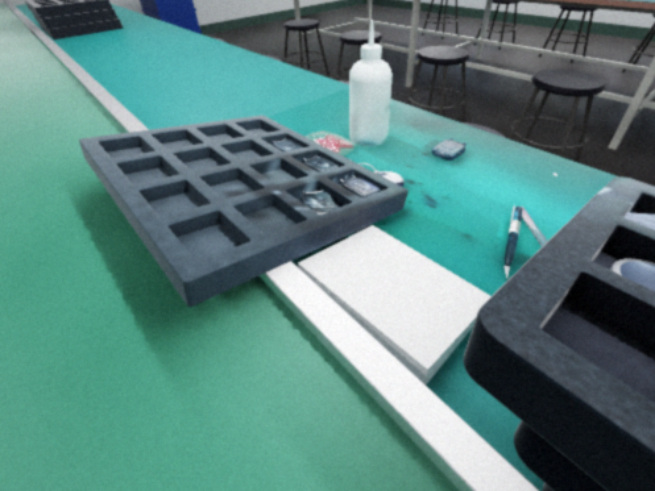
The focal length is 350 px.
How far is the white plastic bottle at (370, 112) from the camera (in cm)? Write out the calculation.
Actual span ~ 14.0 cm
Edges: (370, 60), (370, 145)
Span in pixels = 145 - 60 = 85 px
Depth = focal length * actual span / span in pixels = 350 * 14.0 / 85 = 57.6 cm
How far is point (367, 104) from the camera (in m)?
0.575
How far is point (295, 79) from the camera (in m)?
0.924
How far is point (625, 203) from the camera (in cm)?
27.5
